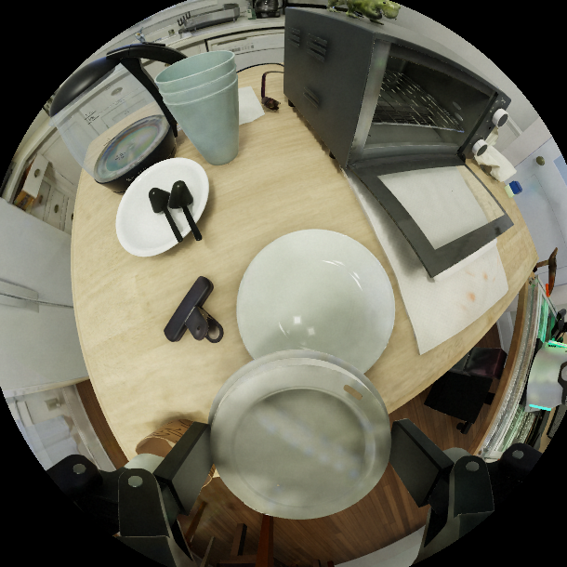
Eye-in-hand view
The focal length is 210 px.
1. Please tell me the depth of the stacked blue-green plastic cups near <214, 120> as seen from the camera.
A. 17.6 centimetres
B. 25.9 centimetres
A.
2. Please tell me the depth of the black scoop near <176, 201> as seen from the camera.
A. 37.1 centimetres
B. 103.6 centimetres
C. 22.2 centimetres
D. 62.0 centimetres
C.
3. Please tell me the depth of the black clip near <203, 323> as seen from the camera.
A. 19.6 centimetres
B. 40.1 centimetres
A.
4. Please tell me the depth of pixel <446, 313> as seen from the camera.
A. 22.5 centimetres
B. 38.8 centimetres
A.
5. Please tell me the depth of pixel <77, 221> as seen from the camera.
A. 25.9 centimetres
B. 51.6 centimetres
A.
6. Please tell me the depth of pixel <409, 313> as seen from the camera.
A. 22.5 centimetres
B. 39.4 centimetres
C. 12.8 centimetres
A.
7. I want to know how far pixel <409, 313> is from pixel <225, 340>.
A. 11.3 centimetres
B. 15.8 centimetres
C. 22.3 centimetres
C.
